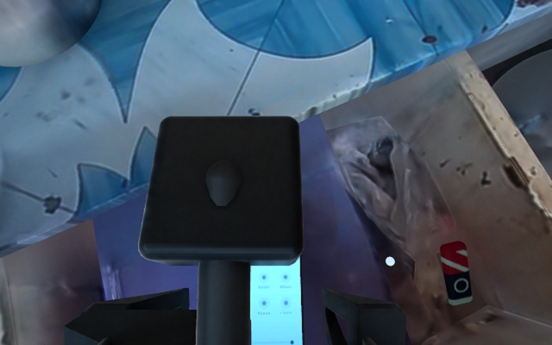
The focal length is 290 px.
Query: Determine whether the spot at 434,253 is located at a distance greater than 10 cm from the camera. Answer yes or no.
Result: Yes
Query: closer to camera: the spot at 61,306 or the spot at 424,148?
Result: The spot at 61,306
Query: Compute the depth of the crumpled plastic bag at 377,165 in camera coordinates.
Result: 25.3 cm
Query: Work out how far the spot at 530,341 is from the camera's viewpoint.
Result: 21.2 cm
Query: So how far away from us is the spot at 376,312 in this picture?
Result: 12.0 cm
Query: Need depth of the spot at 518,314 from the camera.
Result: 24.2 cm
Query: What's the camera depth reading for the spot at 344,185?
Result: 24.9 cm
